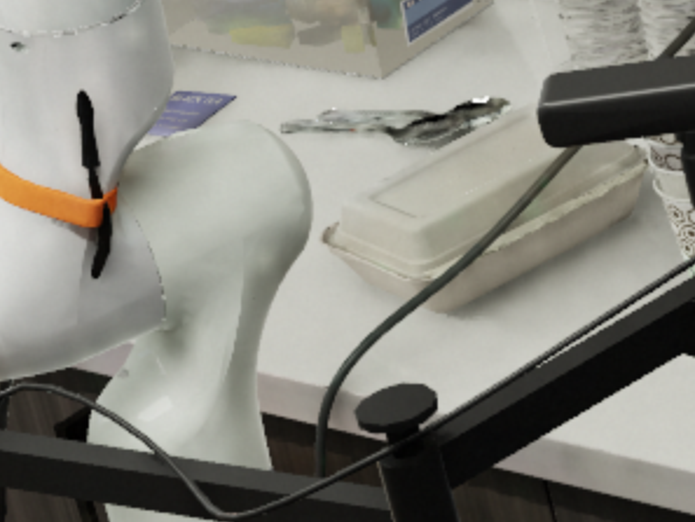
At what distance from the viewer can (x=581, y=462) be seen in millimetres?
3896

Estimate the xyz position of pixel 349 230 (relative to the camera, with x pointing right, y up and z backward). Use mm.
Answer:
(2, 23, -4174)

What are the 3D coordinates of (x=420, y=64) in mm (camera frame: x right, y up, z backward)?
(61, 165, -4571)

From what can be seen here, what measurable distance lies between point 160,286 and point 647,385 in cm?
65.1

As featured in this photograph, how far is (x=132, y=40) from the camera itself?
3306 millimetres

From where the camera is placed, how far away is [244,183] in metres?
3.412

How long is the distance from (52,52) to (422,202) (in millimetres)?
888

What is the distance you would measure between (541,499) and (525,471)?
4.6 centimetres

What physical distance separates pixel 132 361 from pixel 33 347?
0.133 m

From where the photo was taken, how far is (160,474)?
2929 millimetres

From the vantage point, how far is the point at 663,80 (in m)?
2.870

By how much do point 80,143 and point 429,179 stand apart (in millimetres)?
885

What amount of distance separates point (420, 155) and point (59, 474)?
4.776ft

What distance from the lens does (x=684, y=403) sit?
3.907m

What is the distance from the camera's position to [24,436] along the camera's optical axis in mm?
3010

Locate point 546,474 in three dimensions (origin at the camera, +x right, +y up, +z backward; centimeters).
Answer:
(14.4, -15.4, -393.2)

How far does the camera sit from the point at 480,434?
282.6 centimetres

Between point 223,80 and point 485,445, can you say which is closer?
point 485,445

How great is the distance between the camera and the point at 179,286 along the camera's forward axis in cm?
340.1
